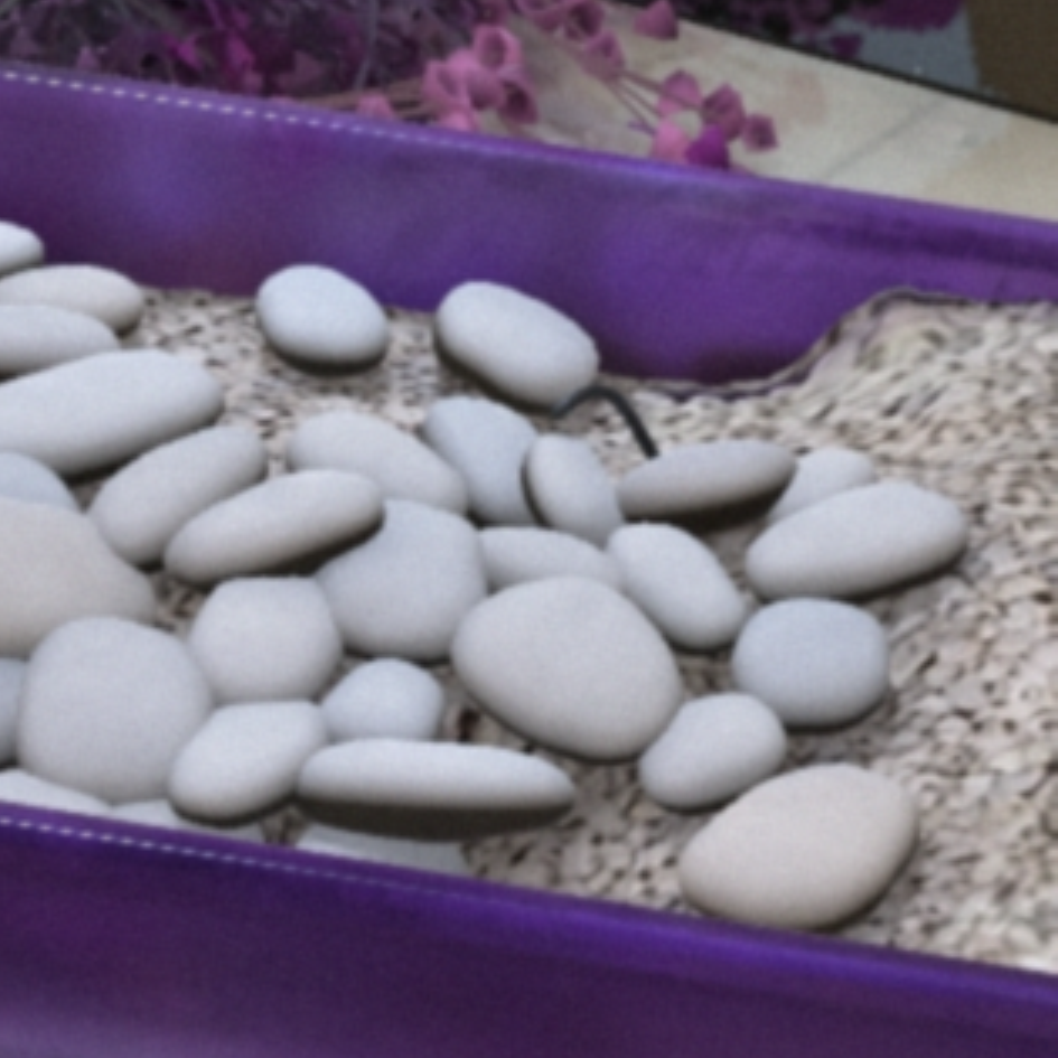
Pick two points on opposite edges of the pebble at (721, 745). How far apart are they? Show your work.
Physical size ≈ 2.1 cm
Edge pixels: (647, 792), (775, 712)
Apparent size = √((775 − 647)² + (792 − 712)²) = 151 px
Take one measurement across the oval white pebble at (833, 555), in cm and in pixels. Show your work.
Physical size ≈ 3.2 cm
Edge pixels: (748, 584), (960, 514)
Apparent size = √((960 − 748)² + (584 − 514)²) = 223 px
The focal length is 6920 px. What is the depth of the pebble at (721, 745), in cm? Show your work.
Distance = focal length × physical size / apparent size = 6920 × 2.1 / 151 = 96.2 cm
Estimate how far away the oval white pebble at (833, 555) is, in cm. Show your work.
Distance = focal length × physical size / apparent size = 6920 × 3.2 / 223 = 99.3 cm
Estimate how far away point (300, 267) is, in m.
1.075
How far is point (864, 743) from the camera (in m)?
0.960
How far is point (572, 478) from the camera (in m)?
1.005
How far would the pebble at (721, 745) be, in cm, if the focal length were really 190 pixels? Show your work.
Distance = focal length × physical size / apparent size = 190 × 2.1 / 151 = 2.6 cm
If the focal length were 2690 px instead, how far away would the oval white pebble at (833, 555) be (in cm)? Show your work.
Distance = focal length × physical size / apparent size = 2690 × 3.2 / 223 = 38.6 cm
